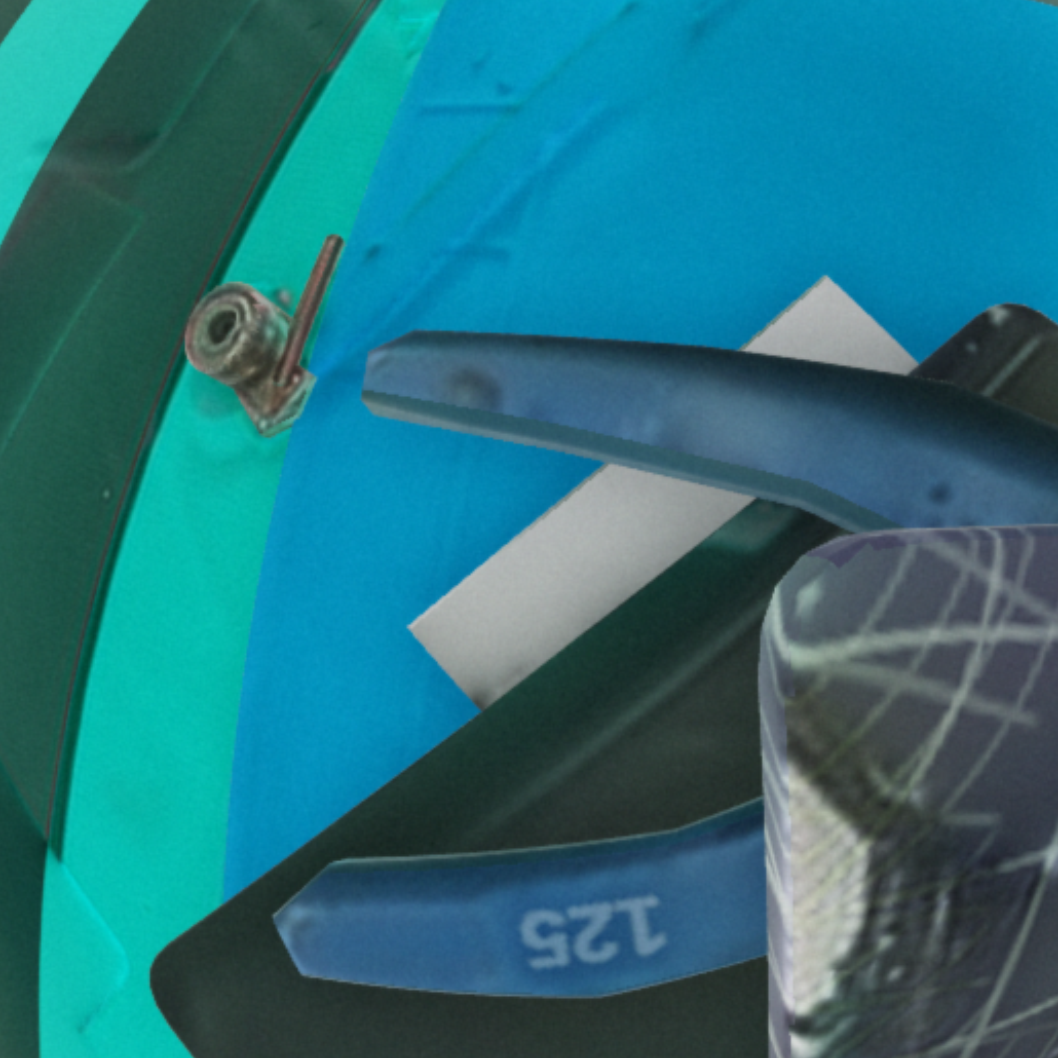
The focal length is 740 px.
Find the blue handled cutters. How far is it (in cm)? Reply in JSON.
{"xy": [878, 473], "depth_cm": 7.4}
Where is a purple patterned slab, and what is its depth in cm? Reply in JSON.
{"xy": [1022, 880], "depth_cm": 4.7}
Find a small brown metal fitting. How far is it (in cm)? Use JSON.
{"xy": [257, 331], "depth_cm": 10.4}
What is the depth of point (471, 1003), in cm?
6.4
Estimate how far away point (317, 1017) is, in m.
0.063
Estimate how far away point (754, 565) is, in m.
0.081
